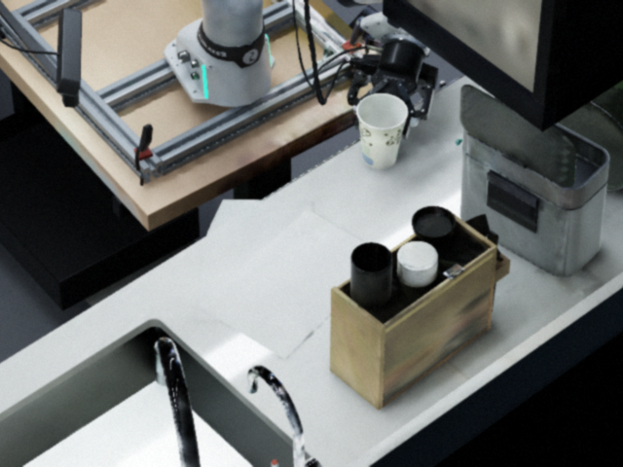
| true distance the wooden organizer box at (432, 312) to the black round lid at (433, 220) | 0.16 metres |
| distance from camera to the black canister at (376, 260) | 3.63 metres |
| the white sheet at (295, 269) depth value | 3.94 metres |
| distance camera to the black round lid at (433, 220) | 3.75 metres |
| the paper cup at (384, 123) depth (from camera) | 4.12 metres |
